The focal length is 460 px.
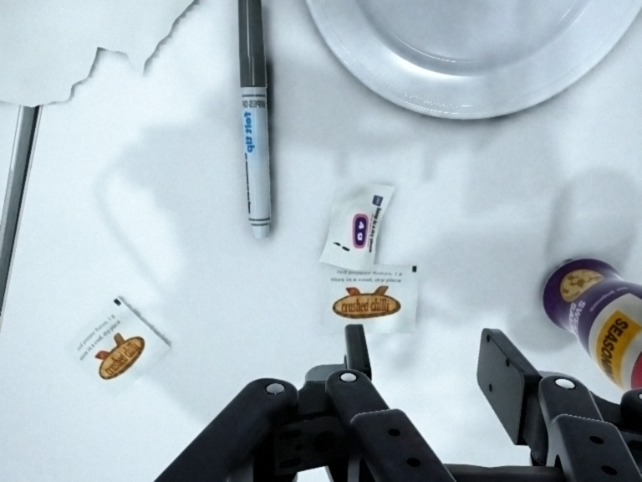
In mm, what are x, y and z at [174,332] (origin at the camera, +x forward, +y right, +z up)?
(311, -99, -62)

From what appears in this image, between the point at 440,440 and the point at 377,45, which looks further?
the point at 440,440

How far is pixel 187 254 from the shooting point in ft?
0.976

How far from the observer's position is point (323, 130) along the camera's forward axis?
27.4 centimetres

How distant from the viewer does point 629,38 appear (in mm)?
254

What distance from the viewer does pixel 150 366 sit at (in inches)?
12.46

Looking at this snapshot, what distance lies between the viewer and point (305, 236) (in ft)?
0.954

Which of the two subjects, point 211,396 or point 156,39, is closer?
point 156,39

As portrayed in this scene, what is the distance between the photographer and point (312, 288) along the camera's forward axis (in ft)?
0.981

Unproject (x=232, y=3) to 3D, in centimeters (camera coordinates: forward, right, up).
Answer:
(26.0, -5.0, 13.3)

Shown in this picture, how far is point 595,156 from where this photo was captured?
270 millimetres

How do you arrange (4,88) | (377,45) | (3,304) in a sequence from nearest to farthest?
(377,45) < (4,88) < (3,304)

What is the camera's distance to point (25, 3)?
26.0cm

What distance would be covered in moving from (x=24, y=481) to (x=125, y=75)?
0.308 m

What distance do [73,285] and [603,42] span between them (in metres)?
0.348

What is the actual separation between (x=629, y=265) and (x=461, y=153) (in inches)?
5.02

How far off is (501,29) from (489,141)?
0.060 m
